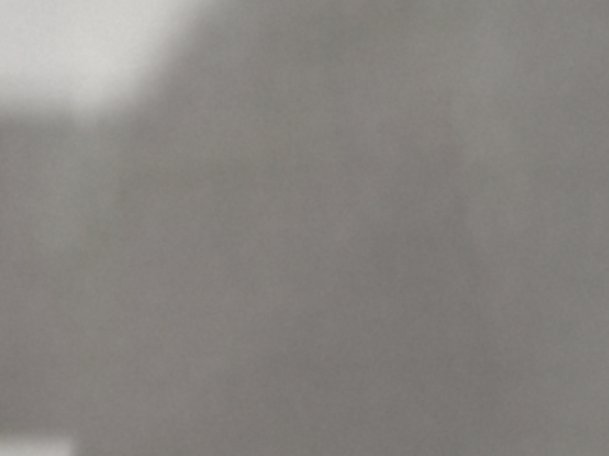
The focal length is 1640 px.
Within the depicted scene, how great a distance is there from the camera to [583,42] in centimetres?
25.0

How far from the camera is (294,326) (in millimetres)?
239

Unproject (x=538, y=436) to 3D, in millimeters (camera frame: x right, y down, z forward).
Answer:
(34, 30, 241)

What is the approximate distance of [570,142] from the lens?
0.811ft

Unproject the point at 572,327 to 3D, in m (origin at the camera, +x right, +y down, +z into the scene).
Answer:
(0.039, 0.015, 0.243)

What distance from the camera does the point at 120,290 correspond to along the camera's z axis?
238 mm

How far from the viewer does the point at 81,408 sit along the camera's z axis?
235 millimetres

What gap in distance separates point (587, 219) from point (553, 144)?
0.040 feet

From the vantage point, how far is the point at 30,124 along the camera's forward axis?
0.787ft

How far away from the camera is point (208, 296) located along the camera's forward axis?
0.239 m

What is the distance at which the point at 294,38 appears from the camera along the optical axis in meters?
0.245

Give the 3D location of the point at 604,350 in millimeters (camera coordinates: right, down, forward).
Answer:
(44, 18, 243)

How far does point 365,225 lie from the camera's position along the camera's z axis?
243mm
